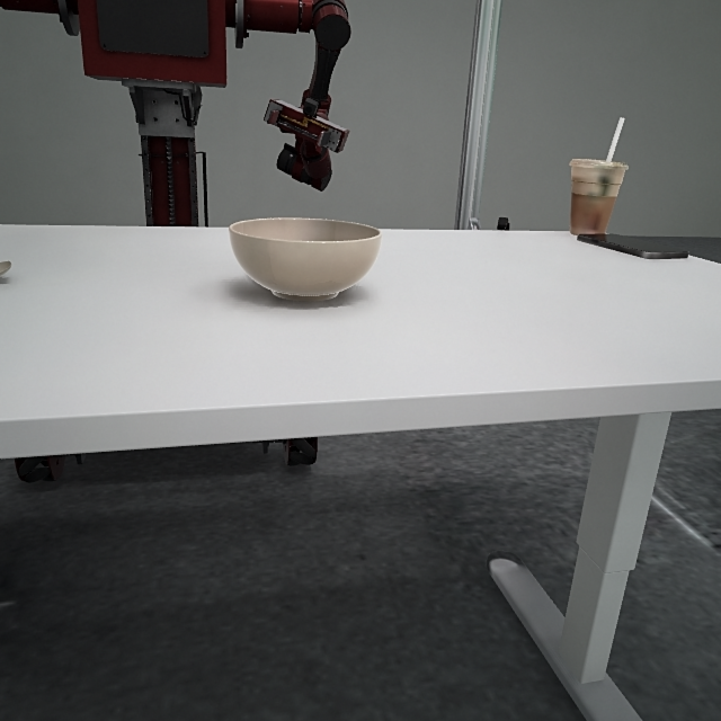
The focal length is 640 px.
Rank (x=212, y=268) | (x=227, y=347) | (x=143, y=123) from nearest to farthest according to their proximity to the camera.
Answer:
(x=227, y=347)
(x=212, y=268)
(x=143, y=123)

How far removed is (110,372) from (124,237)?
540 mm

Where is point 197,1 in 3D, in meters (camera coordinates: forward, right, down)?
(1.372, -0.351, -0.775)

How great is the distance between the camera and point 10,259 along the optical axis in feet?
2.405

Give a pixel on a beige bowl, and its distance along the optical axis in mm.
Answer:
(302, 263), 569 mm

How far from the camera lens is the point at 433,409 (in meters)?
0.420

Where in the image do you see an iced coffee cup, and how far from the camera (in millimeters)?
[586, 212], 1109 millimeters

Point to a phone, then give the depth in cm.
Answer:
(678,254), 95.5 cm

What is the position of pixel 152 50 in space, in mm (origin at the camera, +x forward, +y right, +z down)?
(1385, -453, -677)

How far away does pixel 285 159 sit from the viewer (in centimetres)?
173.8

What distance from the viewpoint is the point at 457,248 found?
952 mm

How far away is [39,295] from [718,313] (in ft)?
2.208

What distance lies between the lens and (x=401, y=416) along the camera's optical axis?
0.416m

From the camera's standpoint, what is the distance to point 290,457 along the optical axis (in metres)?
1.645

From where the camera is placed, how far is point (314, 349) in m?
0.490

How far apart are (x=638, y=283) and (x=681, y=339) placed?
0.236m

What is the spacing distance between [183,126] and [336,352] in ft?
4.558

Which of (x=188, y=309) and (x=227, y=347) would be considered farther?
(x=188, y=309)

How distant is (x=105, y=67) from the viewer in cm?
138.0
